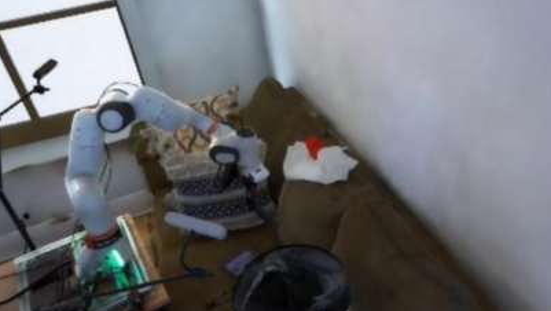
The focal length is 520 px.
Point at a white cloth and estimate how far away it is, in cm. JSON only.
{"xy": [331, 169], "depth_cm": 217.4}
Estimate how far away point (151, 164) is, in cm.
285.9
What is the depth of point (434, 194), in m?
1.872
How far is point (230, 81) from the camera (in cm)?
331.8
